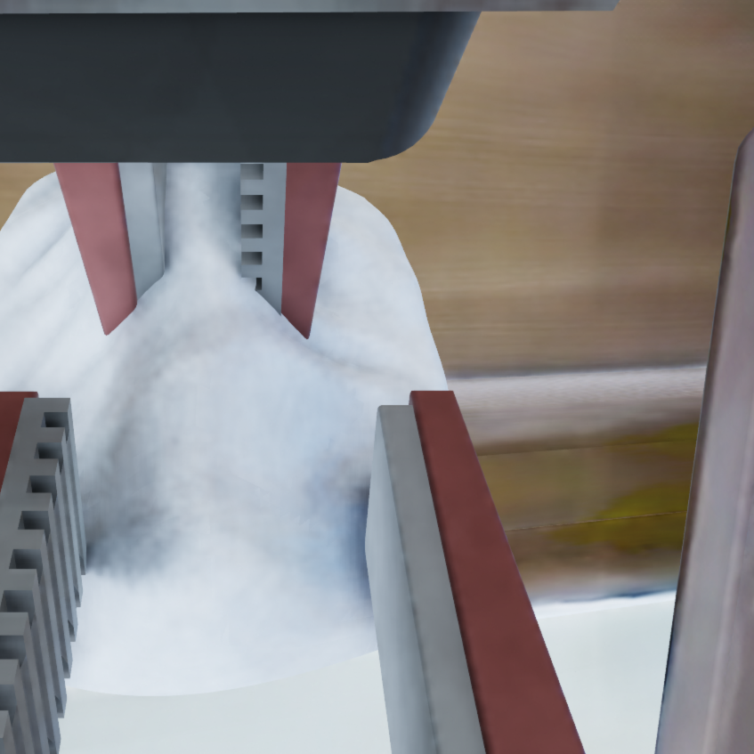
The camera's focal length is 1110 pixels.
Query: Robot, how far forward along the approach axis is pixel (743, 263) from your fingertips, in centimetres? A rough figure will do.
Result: 18
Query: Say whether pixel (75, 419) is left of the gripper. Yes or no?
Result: Yes.
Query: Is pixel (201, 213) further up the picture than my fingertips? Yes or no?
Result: Yes.
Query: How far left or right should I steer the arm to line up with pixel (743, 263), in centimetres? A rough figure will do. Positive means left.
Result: -14
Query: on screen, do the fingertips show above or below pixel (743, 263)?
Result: Below.
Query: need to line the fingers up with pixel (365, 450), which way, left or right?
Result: right
